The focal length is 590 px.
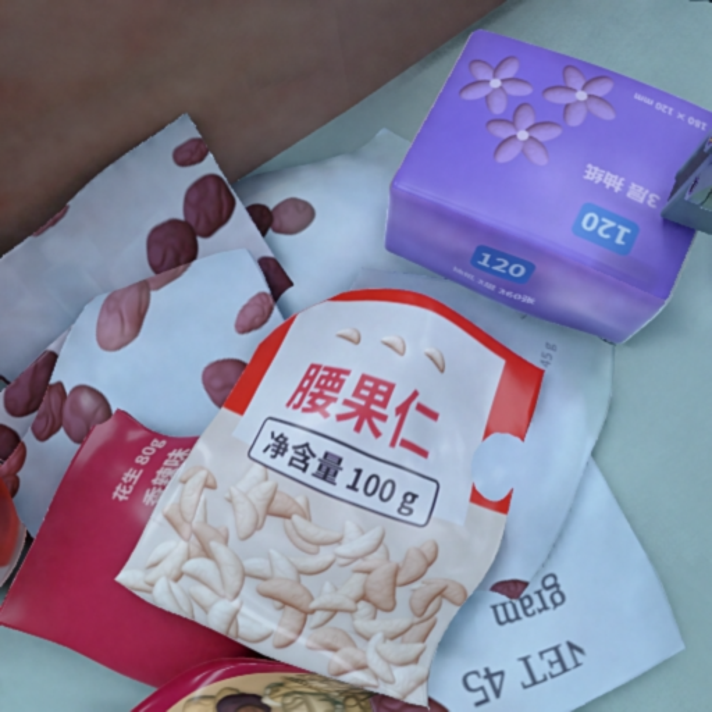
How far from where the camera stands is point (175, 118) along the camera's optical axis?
294 mm

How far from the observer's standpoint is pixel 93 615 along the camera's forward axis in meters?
0.27

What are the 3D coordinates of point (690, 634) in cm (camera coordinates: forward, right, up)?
(28.5, 16.0, -13.4)

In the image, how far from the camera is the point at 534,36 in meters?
0.37

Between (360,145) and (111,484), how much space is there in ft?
0.78

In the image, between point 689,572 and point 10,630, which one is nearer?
point 689,572

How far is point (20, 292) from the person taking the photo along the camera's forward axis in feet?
0.96

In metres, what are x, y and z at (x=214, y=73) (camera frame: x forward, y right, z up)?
(0.285, -0.068, 0.135)

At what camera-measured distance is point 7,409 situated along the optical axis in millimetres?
305

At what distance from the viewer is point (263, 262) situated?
32.6 centimetres

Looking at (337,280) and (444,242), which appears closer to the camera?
(444,242)

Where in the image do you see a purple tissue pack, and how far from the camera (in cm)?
(515, 225), 25.4 cm

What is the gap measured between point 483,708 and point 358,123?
12.54 inches

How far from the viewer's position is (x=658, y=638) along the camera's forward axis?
0.28 meters

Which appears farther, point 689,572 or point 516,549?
point 689,572

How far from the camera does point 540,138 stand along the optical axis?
26.8 cm

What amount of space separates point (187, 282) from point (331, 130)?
0.445ft

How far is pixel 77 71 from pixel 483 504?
248mm
